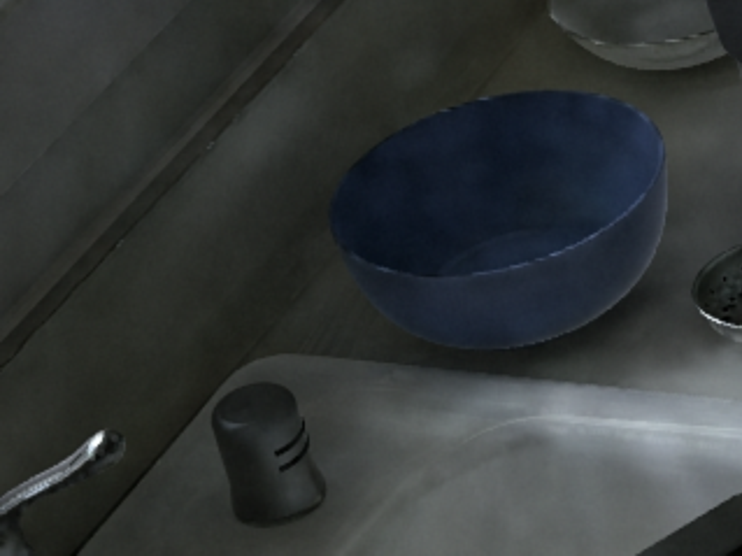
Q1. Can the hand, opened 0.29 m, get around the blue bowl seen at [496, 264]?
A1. yes

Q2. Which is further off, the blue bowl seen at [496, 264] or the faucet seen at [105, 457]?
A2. the blue bowl

